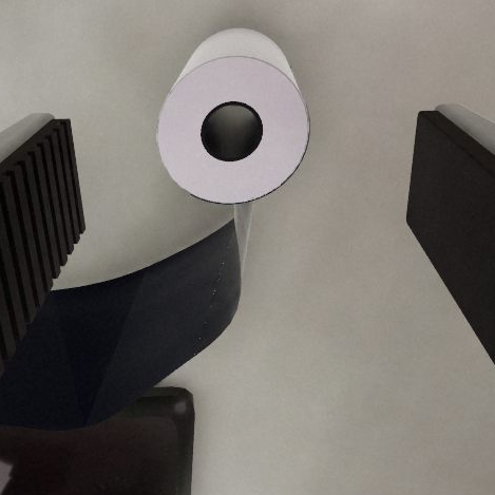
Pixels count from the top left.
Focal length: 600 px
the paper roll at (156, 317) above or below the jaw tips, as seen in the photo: Below.
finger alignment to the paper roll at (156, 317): 2.5 centimetres left, 6.1 centimetres down.
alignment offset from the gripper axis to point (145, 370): 2.5 centimetres left, 6.6 centimetres down.
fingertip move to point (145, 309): 2.9 centimetres left, 6.2 centimetres down, 5.0 centimetres forward.
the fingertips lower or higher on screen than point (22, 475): Higher.
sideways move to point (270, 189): 0.6 centimetres right.
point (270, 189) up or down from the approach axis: Down.
